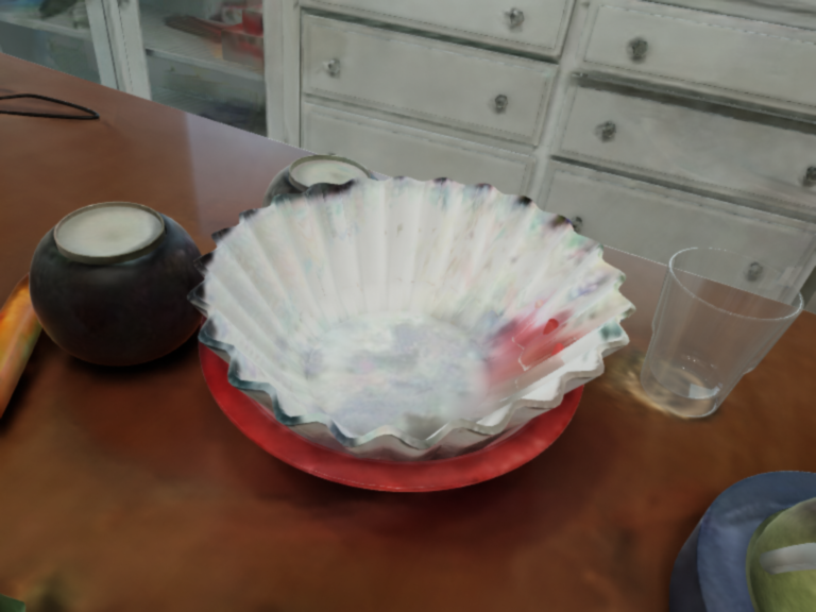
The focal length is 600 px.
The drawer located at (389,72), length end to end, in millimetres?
638

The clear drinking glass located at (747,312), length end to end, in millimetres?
74

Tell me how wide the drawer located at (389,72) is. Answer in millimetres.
192

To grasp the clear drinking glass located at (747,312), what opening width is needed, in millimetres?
48

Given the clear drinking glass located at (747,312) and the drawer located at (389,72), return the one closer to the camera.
clear drinking glass

